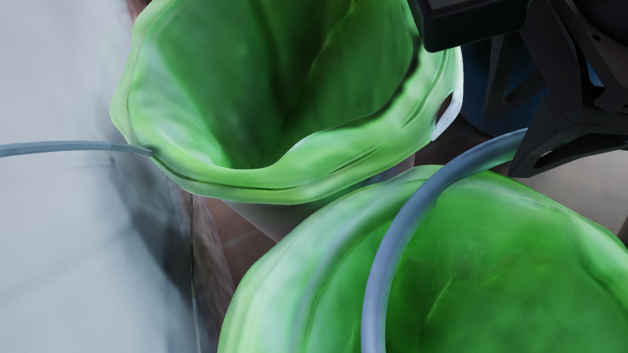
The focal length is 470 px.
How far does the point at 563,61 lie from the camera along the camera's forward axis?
22.6 centimetres

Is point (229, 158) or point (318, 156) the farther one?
point (229, 158)

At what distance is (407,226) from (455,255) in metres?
0.08

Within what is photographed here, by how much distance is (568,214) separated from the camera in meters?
0.30

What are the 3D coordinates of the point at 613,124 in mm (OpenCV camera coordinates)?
(138, -24, 224)

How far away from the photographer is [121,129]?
15.75 inches

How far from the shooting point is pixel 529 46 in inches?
9.56

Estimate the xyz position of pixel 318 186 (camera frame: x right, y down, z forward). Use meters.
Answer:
(0.003, 0.007, 0.334)

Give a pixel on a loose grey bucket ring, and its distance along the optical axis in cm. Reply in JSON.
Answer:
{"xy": [393, 251], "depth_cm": 32.3}

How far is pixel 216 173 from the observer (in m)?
0.34

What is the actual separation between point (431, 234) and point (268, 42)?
0.28 m

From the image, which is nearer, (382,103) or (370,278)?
(370,278)

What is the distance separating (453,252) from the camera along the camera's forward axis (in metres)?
0.38

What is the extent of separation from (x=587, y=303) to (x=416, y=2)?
0.760ft

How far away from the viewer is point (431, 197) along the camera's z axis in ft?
1.07

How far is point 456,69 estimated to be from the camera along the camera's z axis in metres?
0.35

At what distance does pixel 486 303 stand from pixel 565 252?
0.14 m

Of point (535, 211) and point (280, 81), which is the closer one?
point (535, 211)
